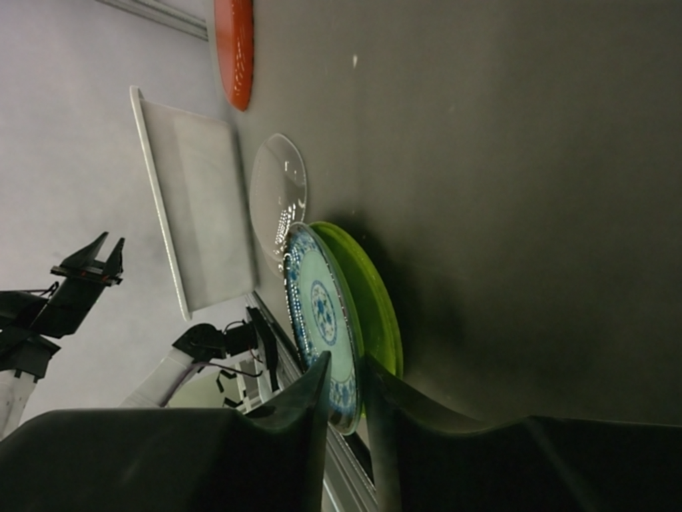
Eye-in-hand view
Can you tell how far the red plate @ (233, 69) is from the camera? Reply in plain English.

Relative to the camera, the red plate @ (233, 69) sits at a depth of 27.2 cm.

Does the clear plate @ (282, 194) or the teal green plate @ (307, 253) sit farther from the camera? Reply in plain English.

As for the clear plate @ (282, 194) and the teal green plate @ (307, 253), the farther away is the clear plate.

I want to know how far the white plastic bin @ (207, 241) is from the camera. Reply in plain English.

Looking through the camera, the white plastic bin @ (207, 241) is about 39.8 cm away.

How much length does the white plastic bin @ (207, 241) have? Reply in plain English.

Tip to tip, the white plastic bin @ (207, 241) measures about 36.8 cm.

